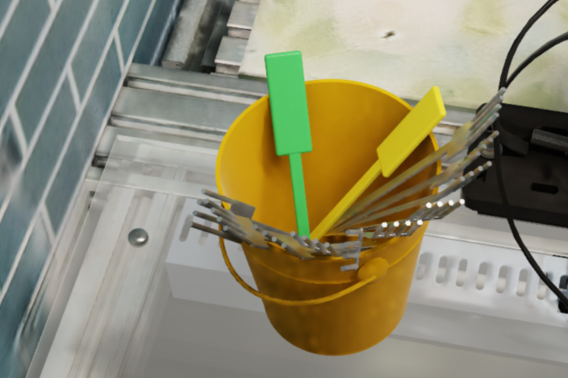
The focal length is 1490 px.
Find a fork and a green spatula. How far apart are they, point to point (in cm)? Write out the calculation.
Fork: pixel (449, 175), depth ≈ 66.7 cm
Green spatula: pixel (296, 133), depth ≈ 73.0 cm
Offset across the image ≈ 7.5 cm
Depth offset = 73.0 - 66.7 = 6.3 cm
Total distance = sqrt(offset across the image^2 + depth offset^2) = sqrt(7.5^2 + 6.3^2) = 9.8 cm
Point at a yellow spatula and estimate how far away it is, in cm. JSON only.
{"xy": [432, 114], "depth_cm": 69.9}
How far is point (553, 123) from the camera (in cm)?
83.8
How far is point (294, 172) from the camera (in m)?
0.737
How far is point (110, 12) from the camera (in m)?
0.837
